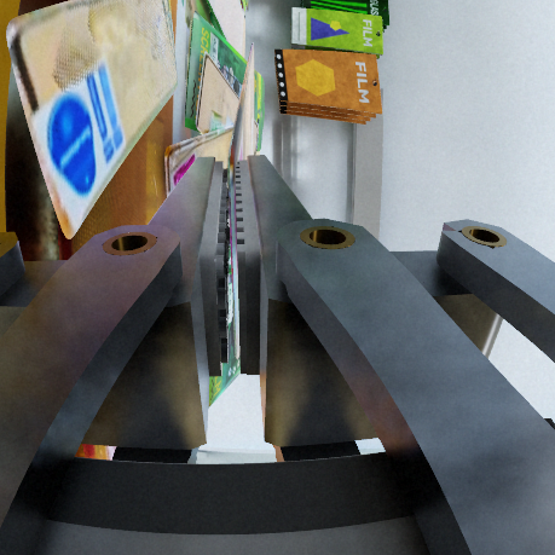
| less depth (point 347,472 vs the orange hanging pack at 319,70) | point 347,472 |
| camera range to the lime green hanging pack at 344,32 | 0.715 m |
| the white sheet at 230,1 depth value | 0.323 m |
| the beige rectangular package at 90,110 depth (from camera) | 0.125 m |
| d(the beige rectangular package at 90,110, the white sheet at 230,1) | 0.284 m |
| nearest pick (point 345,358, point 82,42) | point 345,358 |
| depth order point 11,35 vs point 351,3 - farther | point 351,3 |
